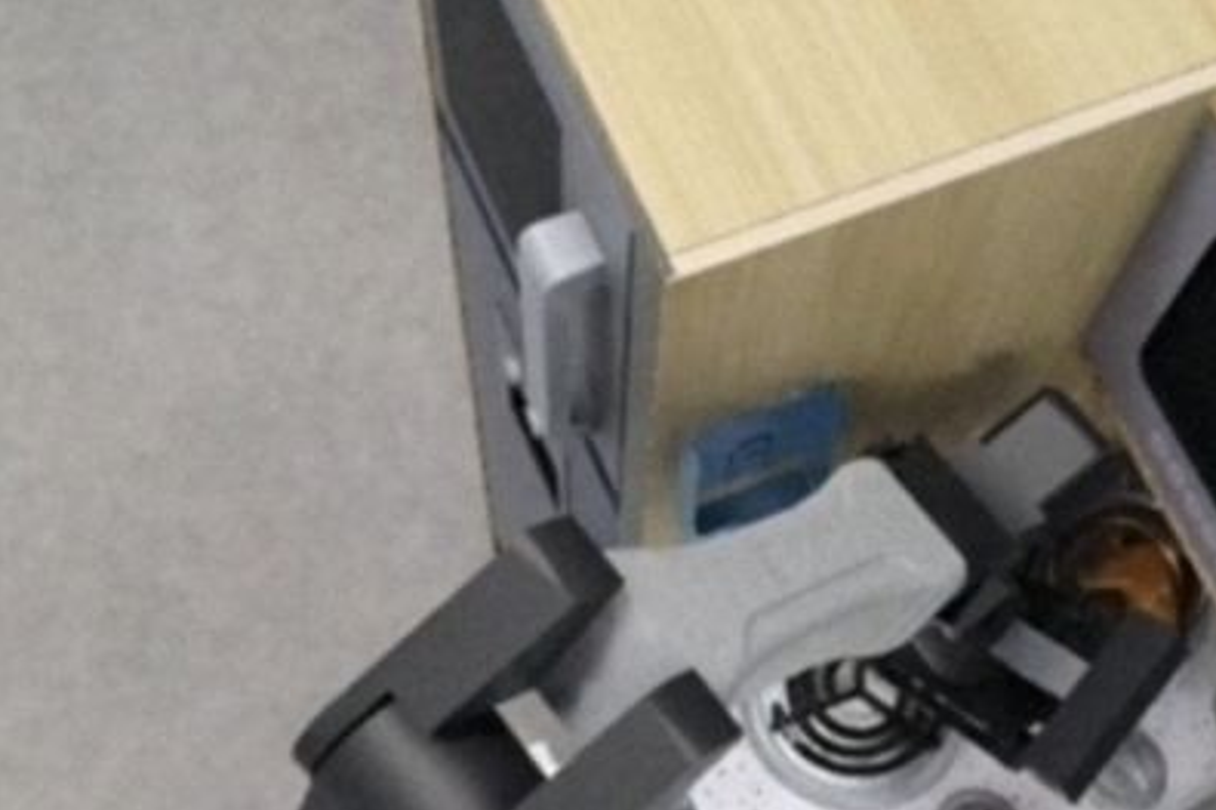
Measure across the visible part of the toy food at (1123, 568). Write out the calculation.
Actual span ≈ 5.7 cm
Edges: (1090, 549), (1175, 598)
Span in the image = √((1175 − 1090)² + (598 − 549)²) = 98 px
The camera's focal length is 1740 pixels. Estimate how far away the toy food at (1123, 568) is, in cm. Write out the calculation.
Distance from the camera = focal length × actual span / span in the image = 1740 × 5.7 / 98 = 101.2 cm
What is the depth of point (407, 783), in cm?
53.7
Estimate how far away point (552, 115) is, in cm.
67.4
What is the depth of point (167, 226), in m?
1.773
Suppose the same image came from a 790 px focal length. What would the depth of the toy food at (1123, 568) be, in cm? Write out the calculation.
Distance from the camera = focal length × actual span / span in the image = 790 × 5.7 / 98 = 45.9 cm
